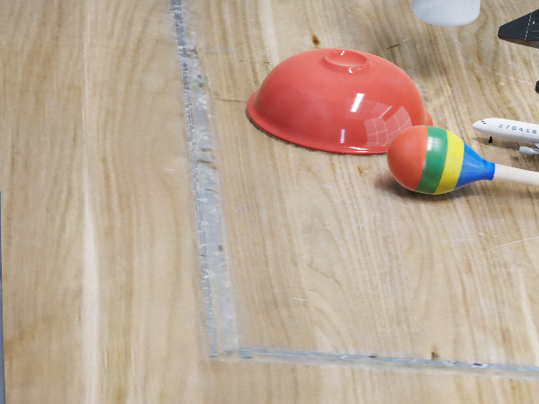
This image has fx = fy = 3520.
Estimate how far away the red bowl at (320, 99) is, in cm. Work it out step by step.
Actual size ≈ 15.2 cm
Edge pixels: (255, 91), (426, 110)
Apparent size = √((426 − 255)² + (110 − 91)²) = 172 px
Depth = focal length × actual size ÷ apparent size = 3520 × 15.2 ÷ 172 = 311.1 cm
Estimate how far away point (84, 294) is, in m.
2.72
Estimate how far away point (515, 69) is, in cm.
326.9
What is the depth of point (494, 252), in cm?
288.9
